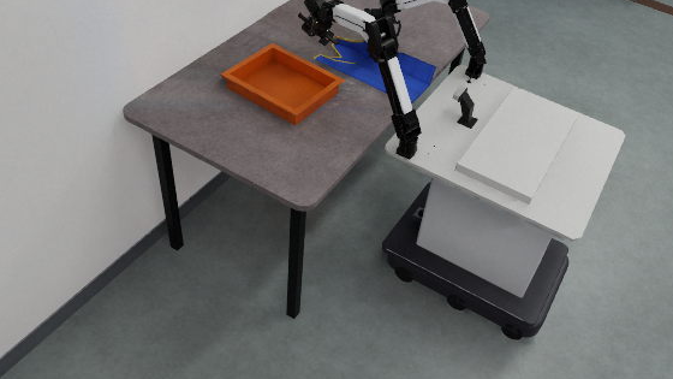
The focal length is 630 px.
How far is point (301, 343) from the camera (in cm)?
242.1
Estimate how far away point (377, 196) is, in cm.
304.0
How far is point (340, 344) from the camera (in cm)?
243.9
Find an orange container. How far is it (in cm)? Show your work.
Position in the image: (285, 86)
Endpoints: (242, 60), (323, 104)
Span in pixels = √((323 − 242)² + (104 − 60)²) = 92 px
True span ≈ 34.8 cm
Depth = focal length × true span / span in pixels = 630 × 34.8 / 92 = 238.3 cm
